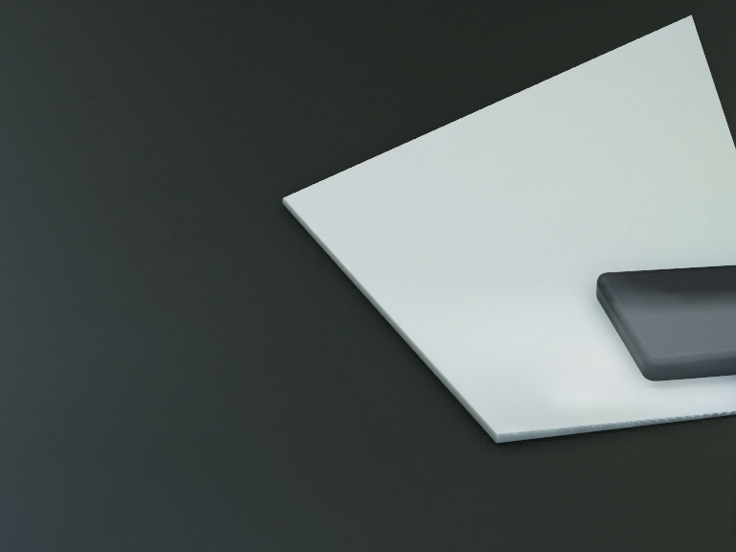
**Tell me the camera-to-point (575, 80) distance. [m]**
The camera is 1.31 m from point (575, 80).

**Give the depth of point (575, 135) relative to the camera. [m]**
Close to 1.29 m.

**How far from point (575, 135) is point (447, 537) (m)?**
I get 0.21 m.

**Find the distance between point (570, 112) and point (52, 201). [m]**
It's about 0.19 m.

